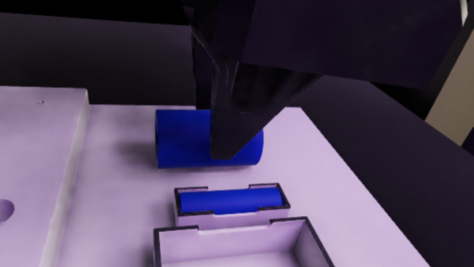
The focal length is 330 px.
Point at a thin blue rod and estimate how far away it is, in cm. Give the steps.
Pixel: (255, 200)
Edges: (180, 204), (281, 198)
Size in the image = sqrt((281 - 180)^2 + (204 - 198)^2) = 101 px
True size ≈ 4.9 cm
Distance = focal length * true size / size in the image = 330 * 4.9 / 101 = 16.0 cm
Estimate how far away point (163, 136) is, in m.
0.170
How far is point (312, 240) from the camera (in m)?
0.138
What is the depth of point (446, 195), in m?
0.219
